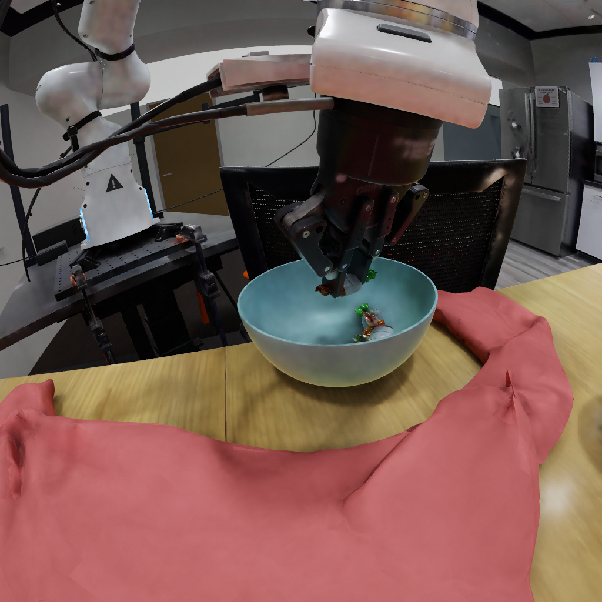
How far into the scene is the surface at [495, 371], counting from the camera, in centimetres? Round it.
~19 centimetres.

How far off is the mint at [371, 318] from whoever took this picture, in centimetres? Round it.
~29 centimetres.

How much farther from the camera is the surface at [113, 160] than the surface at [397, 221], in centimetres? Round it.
~20 centimetres.

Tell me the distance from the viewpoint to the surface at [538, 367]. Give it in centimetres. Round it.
~18 centimetres.

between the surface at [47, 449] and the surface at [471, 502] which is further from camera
The surface at [47, 449].

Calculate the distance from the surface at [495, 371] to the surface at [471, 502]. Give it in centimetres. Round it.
~12 centimetres.

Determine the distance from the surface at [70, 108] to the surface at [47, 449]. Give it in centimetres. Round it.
~55 centimetres.

